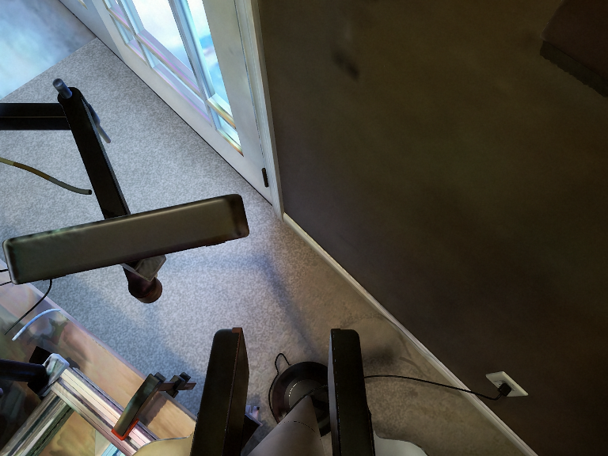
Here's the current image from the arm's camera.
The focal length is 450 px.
Which lies at the greater depth: the patio door at 96,20 or the socket at 492,378?
Answer: the patio door
how far the socket at 492,378 from the patio door at 96,20
(in cm)
Answer: around 182.2 cm
depth of point 353,256
(in cm)
Answer: around 128.9 cm
Straight-line distance, point 390,5 to point 108,340, in cm?
Answer: around 133.8 cm
Would you say point 389,13 lies more than 90 cm from where the camera is?
Answer: no
